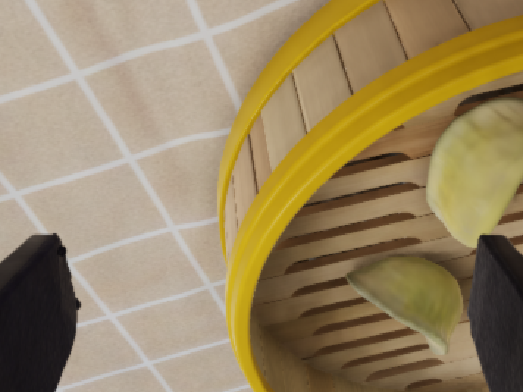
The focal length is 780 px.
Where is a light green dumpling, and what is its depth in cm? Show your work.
Pixel: (485, 163)
Opposite edges: (444, 224), (514, 96)
Size in pixels = √((514 − 444)² + (224 − 96)²) = 146 px
Actual size ≈ 4.8 cm
Depth = focal length × actual size ÷ size in pixels = 780 × 4.8 ÷ 146 = 25.6 cm
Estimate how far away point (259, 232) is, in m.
0.234
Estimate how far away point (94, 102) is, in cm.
27.2
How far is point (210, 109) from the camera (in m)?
0.278
